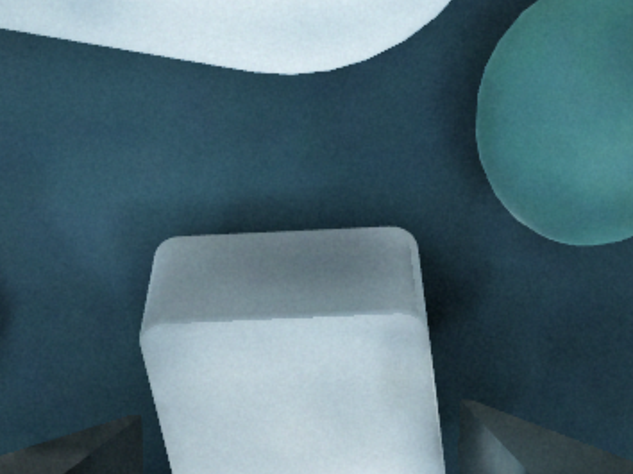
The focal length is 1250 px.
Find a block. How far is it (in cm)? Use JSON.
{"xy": [245, 337], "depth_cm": 16.7}
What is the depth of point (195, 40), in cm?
11.8
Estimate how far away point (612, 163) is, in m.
0.146
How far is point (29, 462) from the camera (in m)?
0.150
